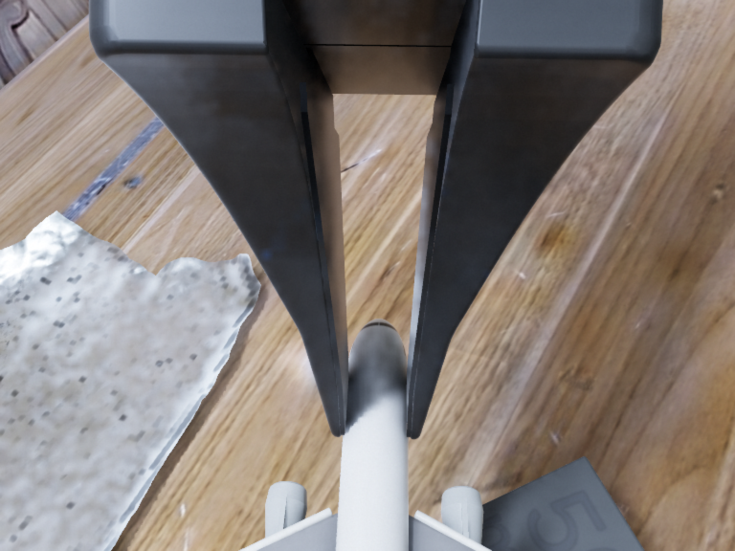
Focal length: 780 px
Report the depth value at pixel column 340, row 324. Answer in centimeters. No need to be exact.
16 cm
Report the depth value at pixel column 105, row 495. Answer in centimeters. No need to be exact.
36 cm
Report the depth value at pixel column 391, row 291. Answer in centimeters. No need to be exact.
39 cm
